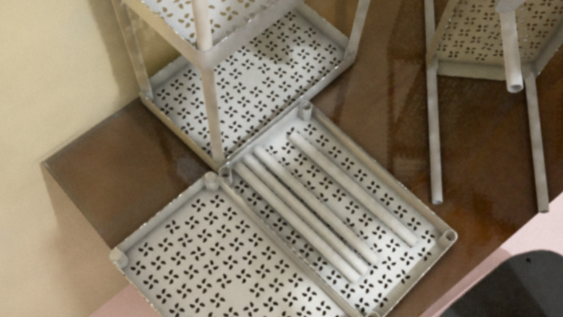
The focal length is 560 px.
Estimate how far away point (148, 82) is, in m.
0.884
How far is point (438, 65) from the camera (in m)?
0.997
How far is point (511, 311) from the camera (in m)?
1.351
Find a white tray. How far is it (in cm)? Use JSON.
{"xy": [413, 207], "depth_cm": 88.1}
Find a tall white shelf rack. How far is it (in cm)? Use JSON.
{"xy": [253, 21], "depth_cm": 63.5}
